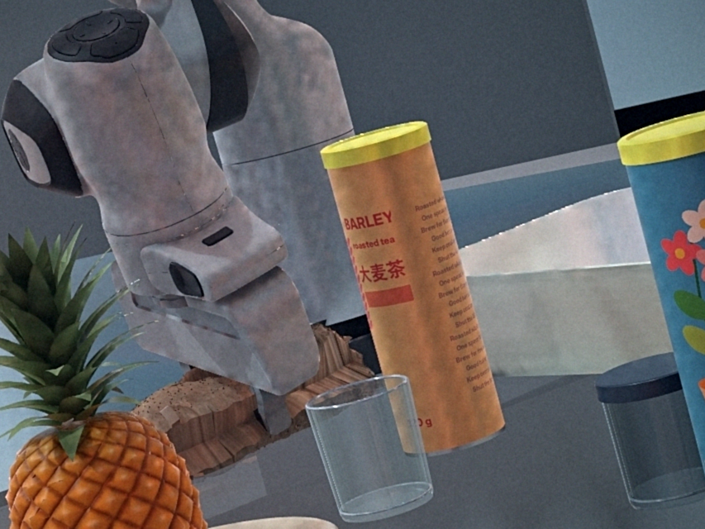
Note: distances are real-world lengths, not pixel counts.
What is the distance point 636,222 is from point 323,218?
275 millimetres

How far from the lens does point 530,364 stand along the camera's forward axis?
6.347 feet

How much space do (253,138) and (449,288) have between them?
550 millimetres

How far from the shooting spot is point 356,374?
6.546 feet

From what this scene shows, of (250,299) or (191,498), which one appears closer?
(191,498)

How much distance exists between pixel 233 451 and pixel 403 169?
27.4cm

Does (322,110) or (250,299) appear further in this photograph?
(322,110)

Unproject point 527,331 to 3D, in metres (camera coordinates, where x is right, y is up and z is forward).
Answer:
(0.116, -0.044, 1.922)

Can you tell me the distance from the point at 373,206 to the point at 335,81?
0.569 metres

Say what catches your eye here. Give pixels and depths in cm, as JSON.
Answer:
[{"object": "orange tea caddy", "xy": [408, 207], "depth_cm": 176.3}, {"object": "pineapple", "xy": [137, 491], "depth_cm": 148.5}, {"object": "empty glass", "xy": [354, 415], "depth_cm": 164.6}]

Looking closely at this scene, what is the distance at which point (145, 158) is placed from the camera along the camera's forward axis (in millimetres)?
1868

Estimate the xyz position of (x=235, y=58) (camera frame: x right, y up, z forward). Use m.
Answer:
(-0.079, 0.140, 1.974)

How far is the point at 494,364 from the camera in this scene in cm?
196.3

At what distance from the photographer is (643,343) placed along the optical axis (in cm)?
184.2

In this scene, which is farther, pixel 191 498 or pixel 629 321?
pixel 629 321

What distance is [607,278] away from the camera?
1.842 metres

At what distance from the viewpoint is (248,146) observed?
7.549ft

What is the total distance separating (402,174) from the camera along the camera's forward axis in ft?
5.777
